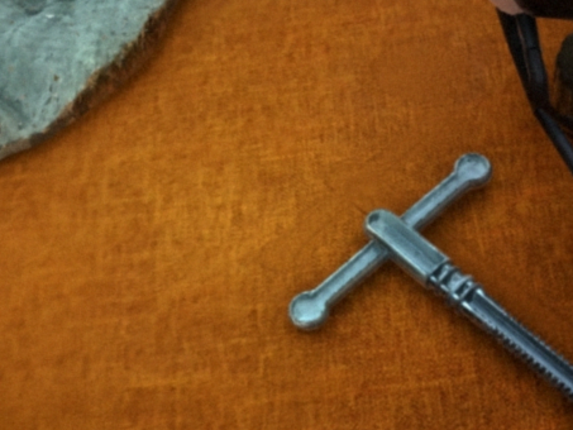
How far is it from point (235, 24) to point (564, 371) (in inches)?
10.23

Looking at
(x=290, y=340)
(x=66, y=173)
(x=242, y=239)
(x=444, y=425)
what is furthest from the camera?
(x=66, y=173)

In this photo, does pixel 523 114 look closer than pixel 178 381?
No

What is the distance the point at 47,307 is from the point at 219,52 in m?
0.168

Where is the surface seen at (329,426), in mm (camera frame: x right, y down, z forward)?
(17, 85, 426)

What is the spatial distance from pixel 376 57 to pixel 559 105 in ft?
0.325

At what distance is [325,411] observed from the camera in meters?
0.430

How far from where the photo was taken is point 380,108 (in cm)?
52.1

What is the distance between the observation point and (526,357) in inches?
16.51

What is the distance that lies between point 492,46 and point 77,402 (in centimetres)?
26.6

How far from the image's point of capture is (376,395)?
0.431 meters

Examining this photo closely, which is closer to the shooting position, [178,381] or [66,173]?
[178,381]

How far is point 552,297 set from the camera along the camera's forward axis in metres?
0.447

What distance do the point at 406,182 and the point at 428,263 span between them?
4.9 centimetres

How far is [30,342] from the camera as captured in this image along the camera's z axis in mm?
465

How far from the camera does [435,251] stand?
1.475ft

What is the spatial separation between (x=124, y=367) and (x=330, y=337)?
0.292 feet

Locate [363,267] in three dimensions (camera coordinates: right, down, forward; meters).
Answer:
(0.033, 0.023, 0.460)

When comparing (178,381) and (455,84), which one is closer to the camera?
(178,381)

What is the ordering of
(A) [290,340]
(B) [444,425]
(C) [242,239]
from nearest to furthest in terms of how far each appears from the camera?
1. (B) [444,425]
2. (A) [290,340]
3. (C) [242,239]

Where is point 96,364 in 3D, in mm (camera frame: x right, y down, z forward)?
(-82, 65, 455)

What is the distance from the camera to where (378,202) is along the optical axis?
0.488m

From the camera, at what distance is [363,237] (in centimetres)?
47.7
